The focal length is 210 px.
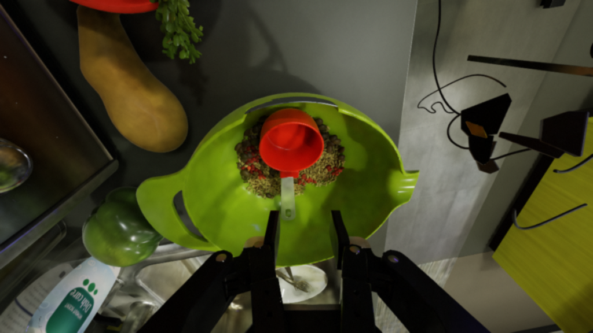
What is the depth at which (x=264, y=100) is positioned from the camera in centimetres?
14.7

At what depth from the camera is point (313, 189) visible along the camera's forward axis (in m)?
0.278

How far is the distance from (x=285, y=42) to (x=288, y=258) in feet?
0.737

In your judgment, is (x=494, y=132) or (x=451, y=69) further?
(x=451, y=69)

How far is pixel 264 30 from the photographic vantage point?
188 millimetres

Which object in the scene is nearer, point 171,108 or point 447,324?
point 447,324

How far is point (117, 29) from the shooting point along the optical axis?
162 mm

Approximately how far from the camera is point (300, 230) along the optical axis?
0.881 feet

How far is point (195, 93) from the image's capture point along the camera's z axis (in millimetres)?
212

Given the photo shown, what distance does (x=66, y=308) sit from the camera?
22.8 centimetres

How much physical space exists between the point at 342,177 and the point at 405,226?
1807 millimetres

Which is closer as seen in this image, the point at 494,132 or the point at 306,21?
the point at 306,21

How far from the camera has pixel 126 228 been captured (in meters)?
0.207

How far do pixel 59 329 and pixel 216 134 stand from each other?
28.5 centimetres

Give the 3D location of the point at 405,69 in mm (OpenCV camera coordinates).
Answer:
(113, -102, 220)

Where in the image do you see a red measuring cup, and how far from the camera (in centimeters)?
[285, 144], 23.2 centimeters

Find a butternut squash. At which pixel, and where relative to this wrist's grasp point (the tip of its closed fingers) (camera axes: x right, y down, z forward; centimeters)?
(138, 90), offset (-12.8, -9.8, 0.1)

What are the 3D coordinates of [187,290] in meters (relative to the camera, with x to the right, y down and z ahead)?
(-0.048, 0.055, 0.093)

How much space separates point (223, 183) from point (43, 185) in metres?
0.133
